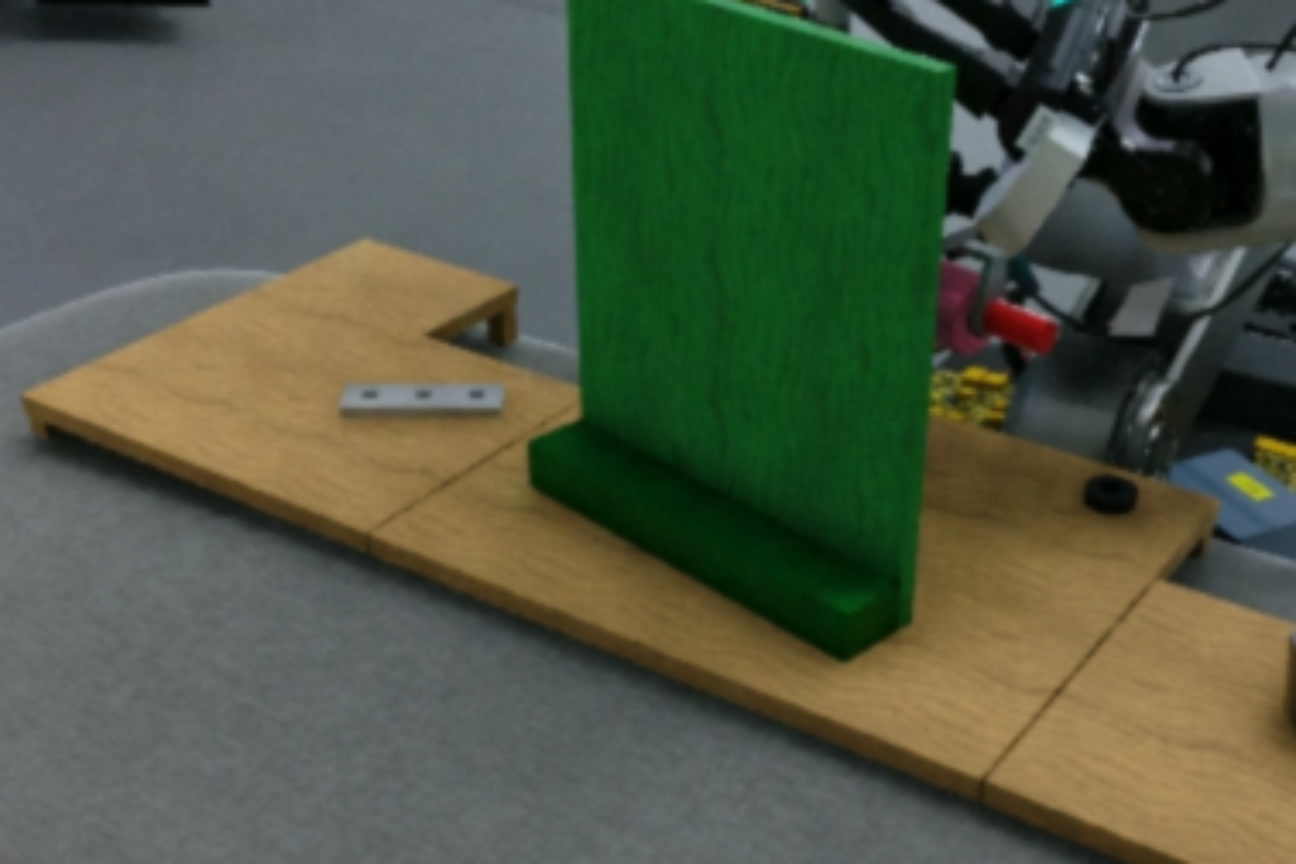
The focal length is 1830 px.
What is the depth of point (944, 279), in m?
0.716
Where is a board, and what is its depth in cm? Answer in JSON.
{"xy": [1020, 574], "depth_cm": 78.7}
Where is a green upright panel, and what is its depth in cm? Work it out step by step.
Location: (807, 471)
Endpoints: (749, 609), (797, 0)
Size in pixels = √((797 - 749)² + (609 - 0)²) = 611 px
True size ≈ 24.1 cm
Depth = focal length · true size / size in pixels = 1830 · 24.1 / 611 = 72.2 cm
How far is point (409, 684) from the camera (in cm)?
74.0
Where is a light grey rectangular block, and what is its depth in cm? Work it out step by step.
Location: (372, 399)
Endpoints: (339, 401), (503, 401)
Size in pixels = 503 - 339 = 164 px
True size ≈ 7.9 cm
Depth = focal length · true size / size in pixels = 1830 · 7.9 / 164 = 88.2 cm
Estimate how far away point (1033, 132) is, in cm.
73.7
